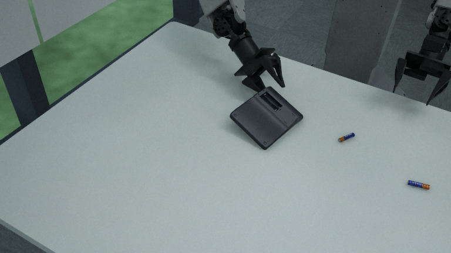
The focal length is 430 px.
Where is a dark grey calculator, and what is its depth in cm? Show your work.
Position in the image: (266, 118)
Endpoints: (248, 98), (284, 134)
Apparent size = √((284 - 248)² + (134 - 98)²) = 51 px
Real size ≈ 11.8 cm
Depth = focal length · real size / apparent size = 430 · 11.8 / 51 = 99.5 cm
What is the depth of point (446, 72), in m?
0.984
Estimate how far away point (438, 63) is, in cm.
100.0
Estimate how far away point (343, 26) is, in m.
1.412
